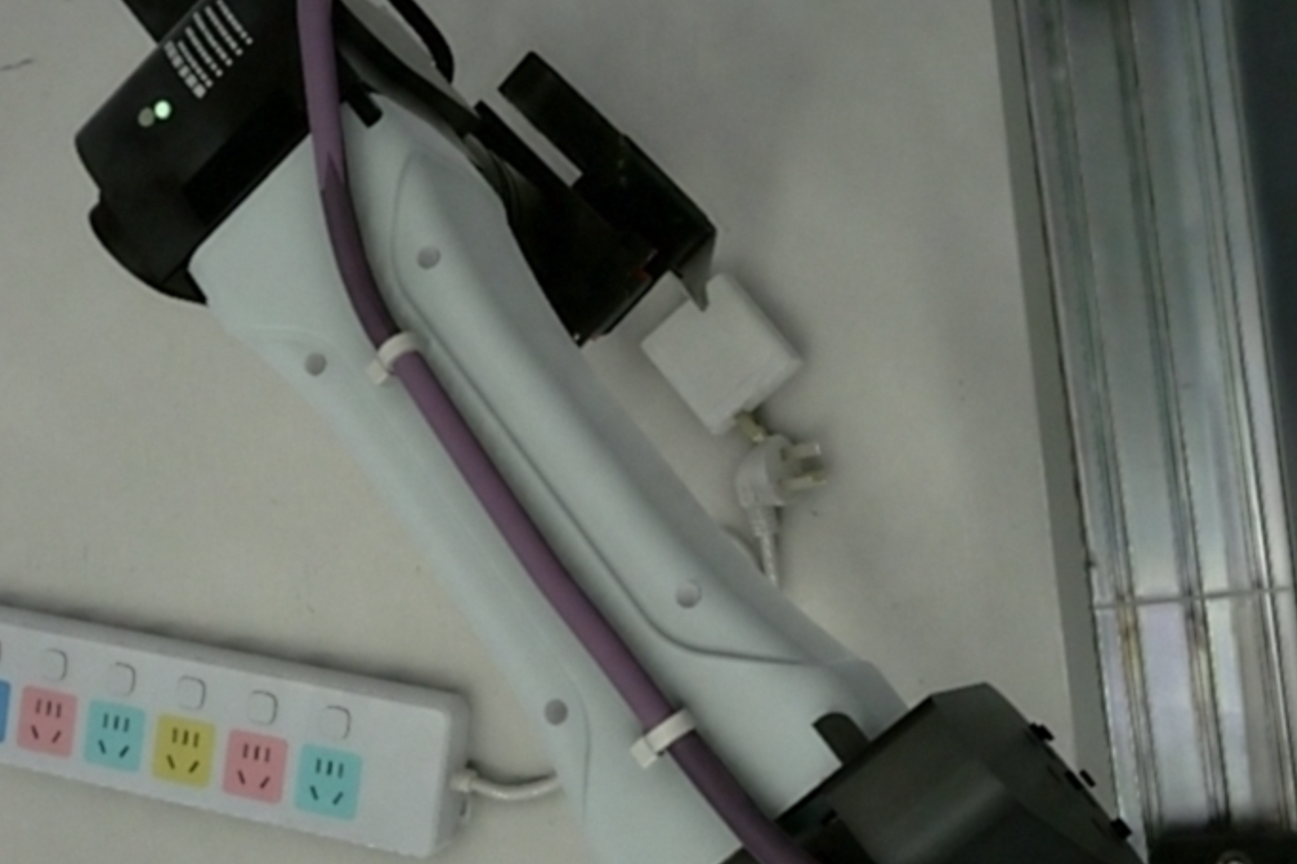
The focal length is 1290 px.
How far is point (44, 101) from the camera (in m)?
0.727
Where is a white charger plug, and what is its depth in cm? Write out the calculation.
Location: (720, 365)
Opposite edges: (680, 305), (761, 401)
Size in pixels = √((761 − 680)² + (401 − 305)²) = 126 px
Physical size ≈ 6.0 cm
Distance from the camera = focal length × physical size ÷ size in pixels = 1290 × 6.0 ÷ 126 = 61.4 cm
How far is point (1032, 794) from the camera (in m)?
0.243
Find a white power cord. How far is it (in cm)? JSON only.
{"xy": [754, 477], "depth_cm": 61.4}
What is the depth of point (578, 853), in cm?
66.5
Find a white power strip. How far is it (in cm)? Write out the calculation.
Location: (124, 682)
Opposite edges: (198, 806), (229, 649)
Size in pixels = √((229 − 198)² + (806 − 649)²) = 160 px
Physical size ≈ 8.3 cm
Distance from the camera = focal length × physical size ÷ size in pixels = 1290 × 8.3 ÷ 160 = 66.9 cm
